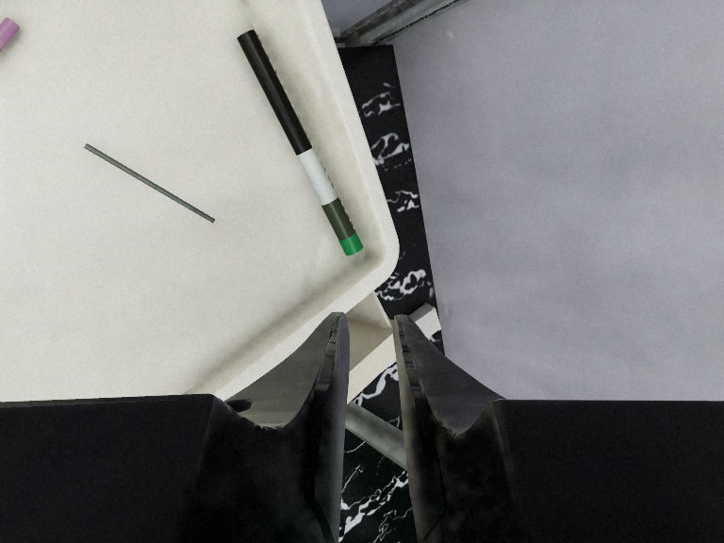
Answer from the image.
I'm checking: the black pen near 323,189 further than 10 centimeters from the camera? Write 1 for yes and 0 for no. 1
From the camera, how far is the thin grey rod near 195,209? About 20.8 centimeters
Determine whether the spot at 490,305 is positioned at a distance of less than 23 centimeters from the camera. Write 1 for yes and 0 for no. 0
